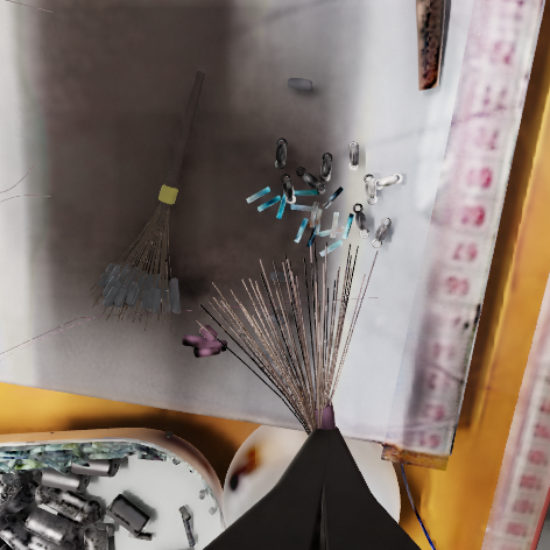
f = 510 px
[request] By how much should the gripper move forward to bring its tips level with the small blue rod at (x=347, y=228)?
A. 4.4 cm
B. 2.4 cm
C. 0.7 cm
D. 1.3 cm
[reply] A
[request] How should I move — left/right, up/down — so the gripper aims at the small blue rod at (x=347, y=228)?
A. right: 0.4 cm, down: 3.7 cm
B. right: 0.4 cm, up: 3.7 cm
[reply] B
